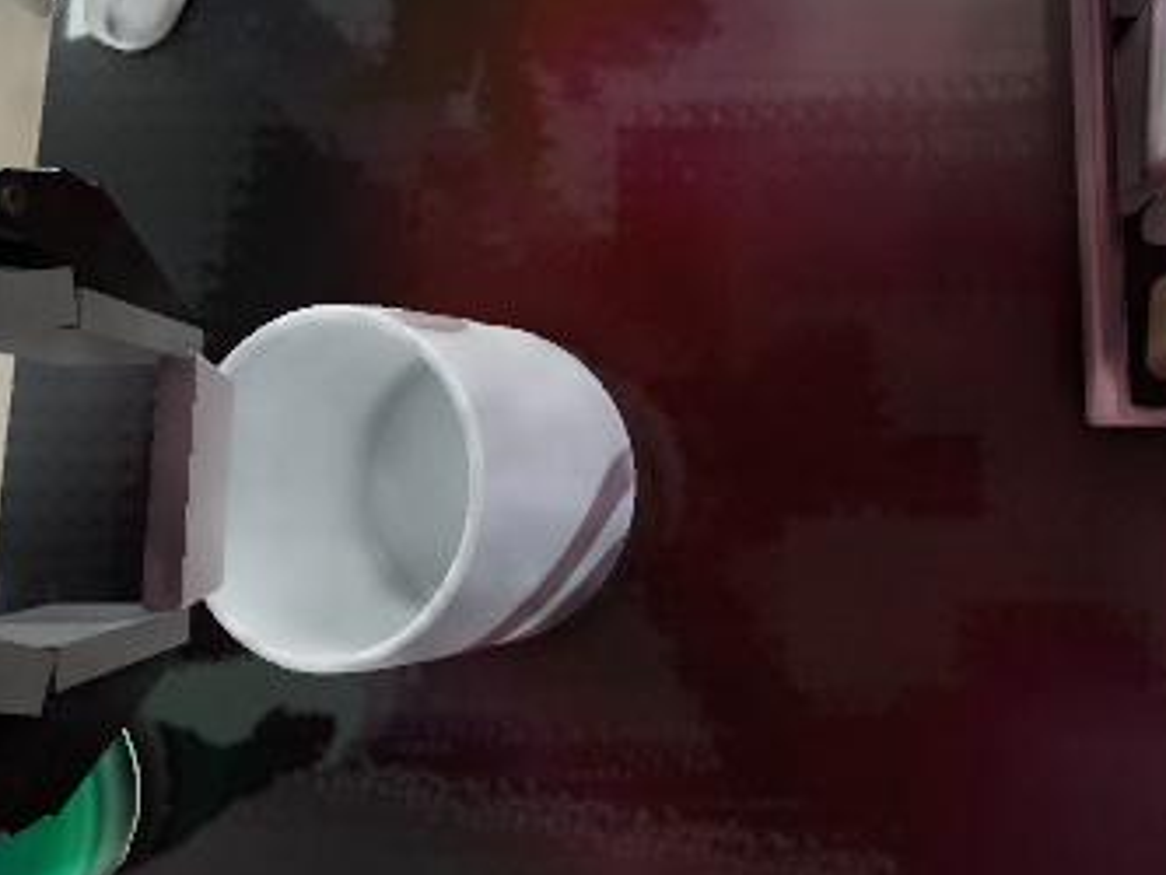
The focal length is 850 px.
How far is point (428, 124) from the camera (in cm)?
30.1
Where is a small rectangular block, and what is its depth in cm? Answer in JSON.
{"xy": [197, 526], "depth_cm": 15.3}
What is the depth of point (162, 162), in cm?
35.0
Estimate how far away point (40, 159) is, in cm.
38.0
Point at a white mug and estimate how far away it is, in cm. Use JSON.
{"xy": [435, 432], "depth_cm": 27.8}
